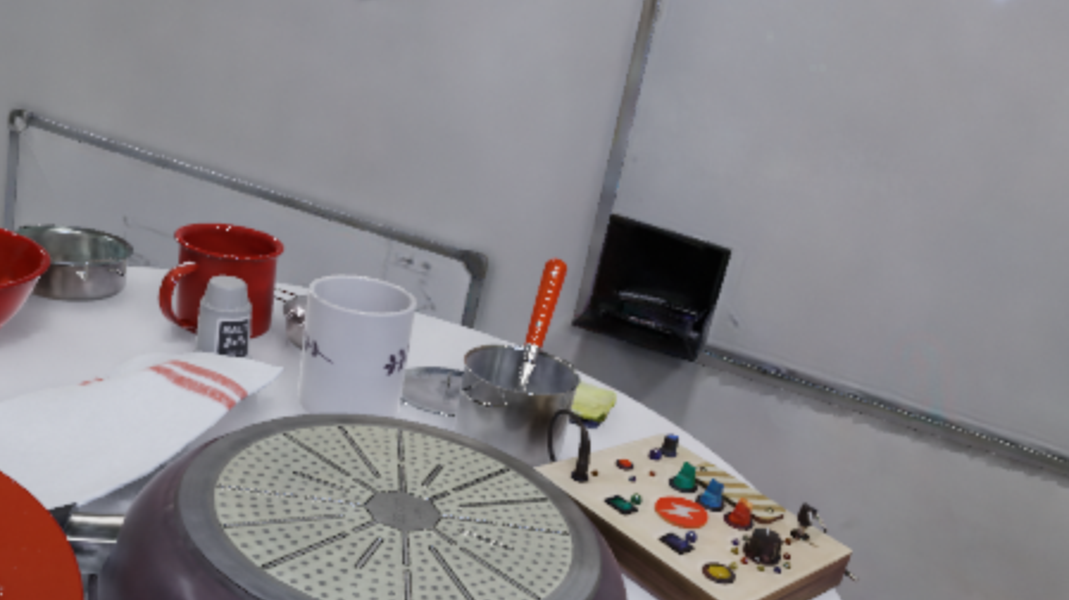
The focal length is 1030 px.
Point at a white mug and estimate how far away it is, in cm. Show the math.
Position in the image: (332, 372)
Edges: (302, 341), (406, 352)
Span in the image = sqrt((406 - 302)^2 + (352 - 341)^2) = 105 px
Physical span ≈ 7.9 cm
Depth = focal length * physical span / span in the image = 1030 * 7.9 / 105 = 77.5 cm
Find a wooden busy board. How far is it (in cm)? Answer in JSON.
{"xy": [653, 482], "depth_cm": 78.0}
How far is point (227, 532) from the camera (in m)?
0.523
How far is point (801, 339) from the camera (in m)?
1.641
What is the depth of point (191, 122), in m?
1.750
